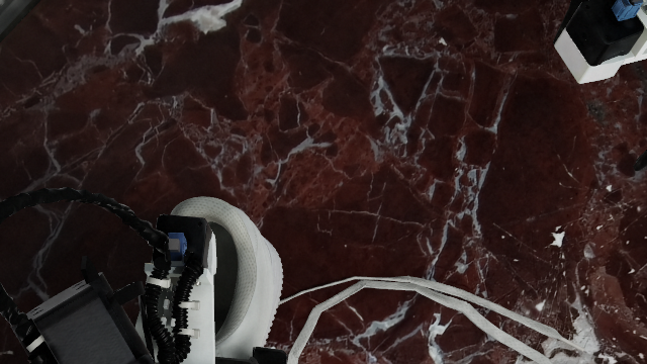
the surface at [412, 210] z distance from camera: 5.7 feet.
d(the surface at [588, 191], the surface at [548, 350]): 0.4 feet.
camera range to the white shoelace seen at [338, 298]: 5.7 feet.
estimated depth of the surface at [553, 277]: 5.7 feet.
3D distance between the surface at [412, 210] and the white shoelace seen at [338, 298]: 0.3 feet.
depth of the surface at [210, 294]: 5.0 feet.
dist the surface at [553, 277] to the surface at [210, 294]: 1.0 feet.
